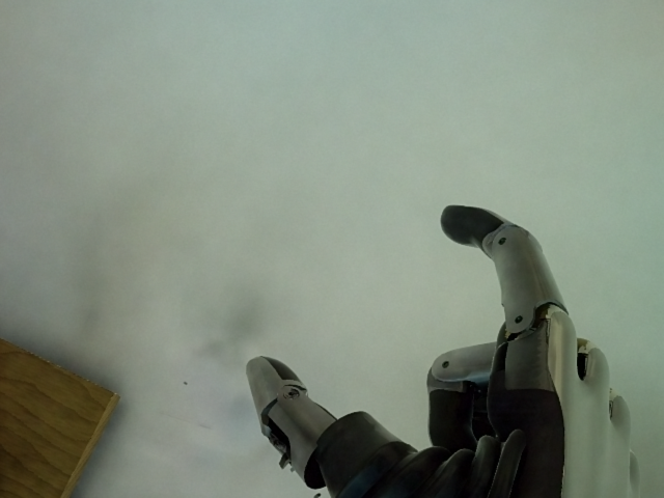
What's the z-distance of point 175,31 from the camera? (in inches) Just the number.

18.4

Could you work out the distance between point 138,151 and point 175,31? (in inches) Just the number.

2.3

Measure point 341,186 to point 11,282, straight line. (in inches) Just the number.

5.6

